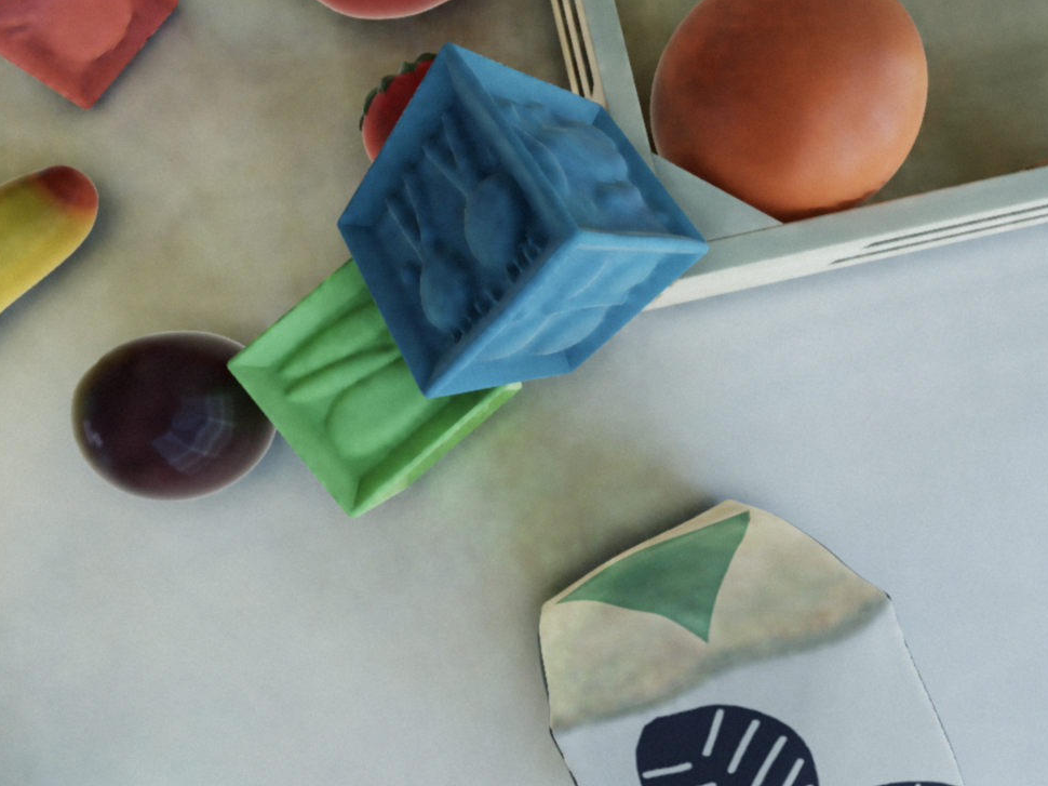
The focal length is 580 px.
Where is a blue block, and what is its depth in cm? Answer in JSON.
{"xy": [455, 228], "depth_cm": 12.6}
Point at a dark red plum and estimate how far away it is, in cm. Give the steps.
Location: (197, 441)
Edges: (138, 337), (199, 498)
Span in the image = sqrt((199 - 138)**2 + (498 - 337)**2) = 172 px
Actual span ~ 5.0 cm
Depth = focal length * actual span / span in the image = 580 * 5.0 / 172 = 16.9 cm
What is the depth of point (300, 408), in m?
0.16
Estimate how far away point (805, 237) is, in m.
0.15
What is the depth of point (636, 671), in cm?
13.0
